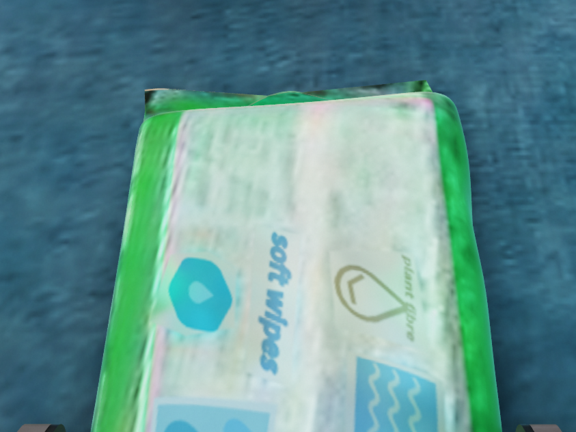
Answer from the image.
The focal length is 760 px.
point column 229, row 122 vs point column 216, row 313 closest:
point column 216, row 313
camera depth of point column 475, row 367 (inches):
5.5
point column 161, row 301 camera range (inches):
5.9
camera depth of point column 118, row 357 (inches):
5.8
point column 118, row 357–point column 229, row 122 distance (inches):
2.2
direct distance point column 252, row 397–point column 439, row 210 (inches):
2.1
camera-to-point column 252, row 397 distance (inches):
5.4
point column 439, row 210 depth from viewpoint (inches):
6.1
